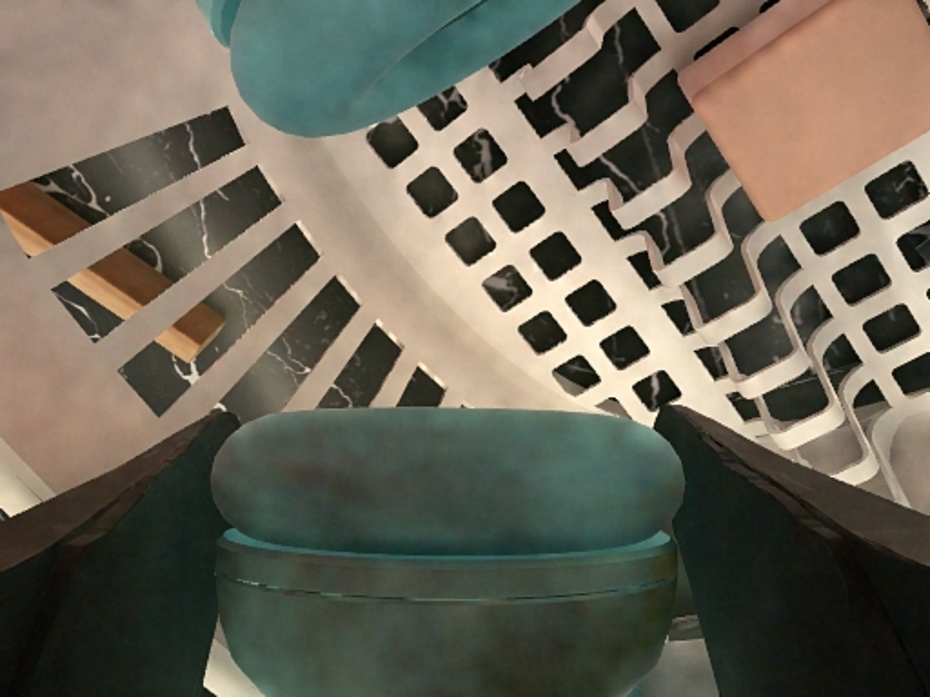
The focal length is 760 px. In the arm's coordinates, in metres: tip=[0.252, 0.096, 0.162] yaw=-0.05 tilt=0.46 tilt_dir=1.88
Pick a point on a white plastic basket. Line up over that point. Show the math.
White plastic basket: pixel (59, 118)
Going straight down, the gripper lands at: (521, 189)
Gap right in the image: about -0.096 m
Gap up in the image: about 0.044 m
Image right, in the arm's axes = (cos(yaw), sin(yaw)) = (cos(-0.05), sin(-0.05)) = (0.999, -0.050)
Image up, in the arm's axes = (-sin(yaw), cos(yaw)) = (0.050, 0.999)
Move = gap right * image right + gap up * image up = -0.096 * (0.999, -0.050) + 0.044 * (0.050, 0.999) = (-0.094, 0.049) m
Goal = tip + move = (0.252, 0.096) + (-0.094, 0.049) = (0.158, 0.145) m
Distance to move = sqrt((-0.094)^2 + 0.049^2) = 0.106 m
Already lined up (within 0.02 m)? 0.106 >= 0.02, so no
